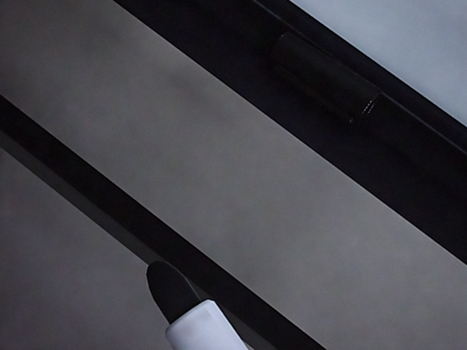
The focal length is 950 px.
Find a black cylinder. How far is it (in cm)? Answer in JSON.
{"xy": [342, 99], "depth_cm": 30.3}
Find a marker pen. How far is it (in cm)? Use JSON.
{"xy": [196, 325], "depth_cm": 9.8}
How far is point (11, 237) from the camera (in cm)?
94.3
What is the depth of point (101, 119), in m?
1.017
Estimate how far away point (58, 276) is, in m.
0.930
